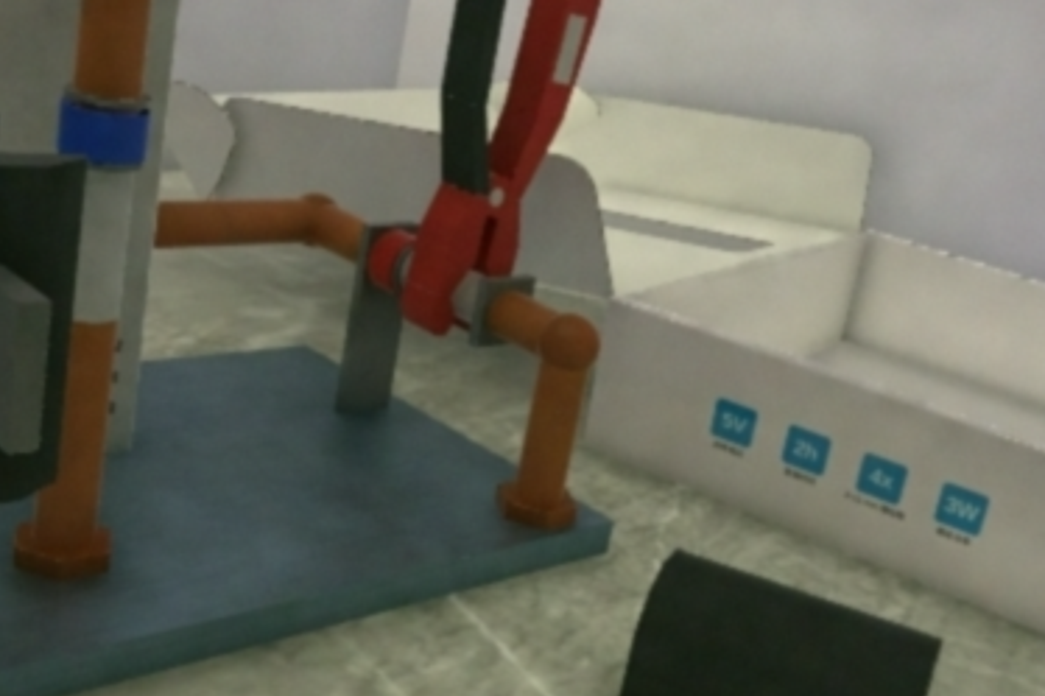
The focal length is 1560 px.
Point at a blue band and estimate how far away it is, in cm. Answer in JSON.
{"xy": [107, 135], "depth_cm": 36.8}
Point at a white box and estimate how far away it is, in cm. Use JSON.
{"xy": [973, 468], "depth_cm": 52.8}
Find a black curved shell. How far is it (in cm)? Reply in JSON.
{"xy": [789, 663], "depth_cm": 40.5}
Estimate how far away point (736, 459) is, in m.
0.574
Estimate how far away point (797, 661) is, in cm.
40.4
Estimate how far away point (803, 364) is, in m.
0.551
